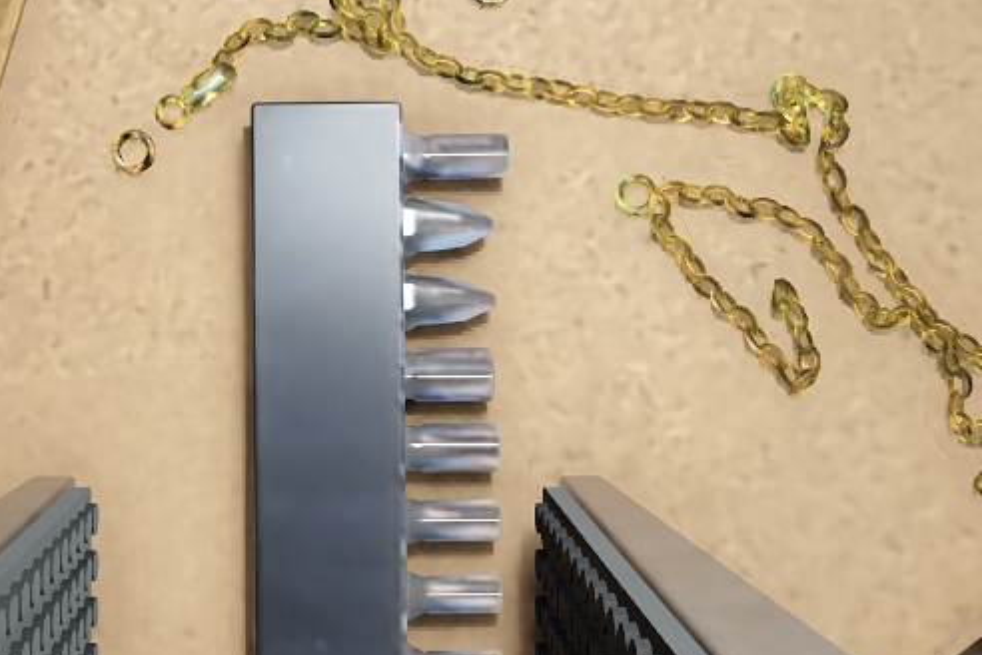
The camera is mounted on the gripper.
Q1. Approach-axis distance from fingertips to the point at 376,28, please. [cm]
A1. 1.6cm

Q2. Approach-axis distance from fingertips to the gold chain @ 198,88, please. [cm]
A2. 1.4cm

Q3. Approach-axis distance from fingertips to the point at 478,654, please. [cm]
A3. 1.1cm

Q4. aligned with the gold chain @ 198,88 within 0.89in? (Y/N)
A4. N

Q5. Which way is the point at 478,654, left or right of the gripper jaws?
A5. right

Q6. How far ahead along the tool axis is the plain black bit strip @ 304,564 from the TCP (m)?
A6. 0.007m

